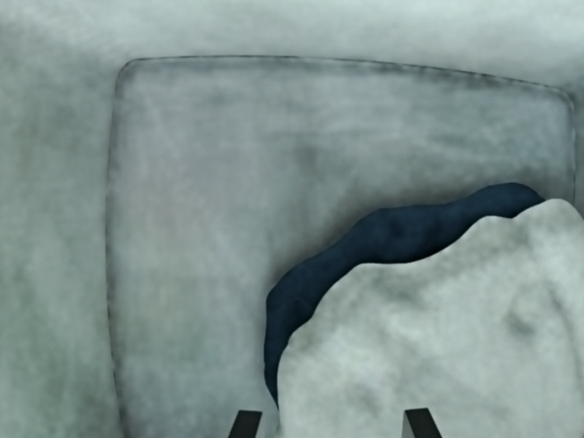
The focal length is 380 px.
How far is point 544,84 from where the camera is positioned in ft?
0.57

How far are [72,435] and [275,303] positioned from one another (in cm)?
13.0

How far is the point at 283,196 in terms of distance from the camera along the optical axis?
19.4cm

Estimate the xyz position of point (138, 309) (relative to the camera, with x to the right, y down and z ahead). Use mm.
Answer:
(-88, 52, 203)

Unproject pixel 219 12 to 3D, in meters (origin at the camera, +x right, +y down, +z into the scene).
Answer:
(-0.031, -0.084, 0.140)

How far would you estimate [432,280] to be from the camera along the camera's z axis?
0.13 m

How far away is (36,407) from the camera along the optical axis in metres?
0.13

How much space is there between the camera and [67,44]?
0.14m

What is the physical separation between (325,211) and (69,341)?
147 millimetres

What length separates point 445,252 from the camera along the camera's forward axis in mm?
142

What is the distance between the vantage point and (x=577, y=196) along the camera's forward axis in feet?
0.58

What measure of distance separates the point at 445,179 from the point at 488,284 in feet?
0.25

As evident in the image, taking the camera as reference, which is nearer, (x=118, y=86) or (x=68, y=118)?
(x=68, y=118)

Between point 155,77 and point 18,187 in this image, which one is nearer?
point 18,187

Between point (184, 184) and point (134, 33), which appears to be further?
point (184, 184)

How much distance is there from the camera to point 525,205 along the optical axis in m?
0.15

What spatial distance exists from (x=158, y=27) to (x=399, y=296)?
15.4cm

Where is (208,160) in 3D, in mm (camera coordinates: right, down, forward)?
(-44, -30, 196)

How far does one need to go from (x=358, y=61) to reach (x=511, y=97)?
0.295 feet

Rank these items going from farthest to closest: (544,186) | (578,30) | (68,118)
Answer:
(544,186) → (68,118) → (578,30)

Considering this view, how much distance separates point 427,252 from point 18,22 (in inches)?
7.59

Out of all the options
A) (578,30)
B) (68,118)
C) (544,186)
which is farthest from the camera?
(544,186)

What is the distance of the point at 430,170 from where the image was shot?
18.8 cm
